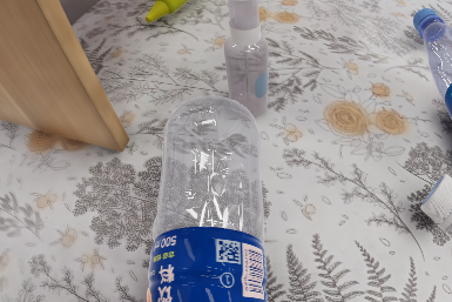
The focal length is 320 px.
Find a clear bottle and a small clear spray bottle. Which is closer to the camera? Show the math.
Clear bottle: at (189, 276), depth ≈ 14.2 cm
Small clear spray bottle: at (248, 89), depth ≈ 23.0 cm
Comparison: 14.2 < 23.0
Closer to the camera: clear bottle
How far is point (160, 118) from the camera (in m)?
0.272
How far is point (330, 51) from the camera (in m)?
0.293
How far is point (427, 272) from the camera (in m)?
0.185
